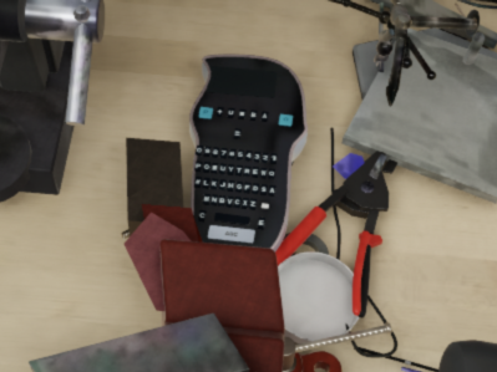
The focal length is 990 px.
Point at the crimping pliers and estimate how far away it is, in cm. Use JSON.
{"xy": [373, 197], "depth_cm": 87.5}
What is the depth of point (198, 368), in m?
0.64
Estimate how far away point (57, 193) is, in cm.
89.6
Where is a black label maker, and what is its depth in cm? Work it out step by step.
Position in the image: (239, 204)
Edges: (193, 144), (296, 156)
Apparent span = sqrt((296 - 193)^2 + (156 - 144)^2) = 104 px
True span ≈ 9.3 cm
Distance = focal length * true span / apparent span = 990 * 9.3 / 104 = 88.5 cm
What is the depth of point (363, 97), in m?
0.94
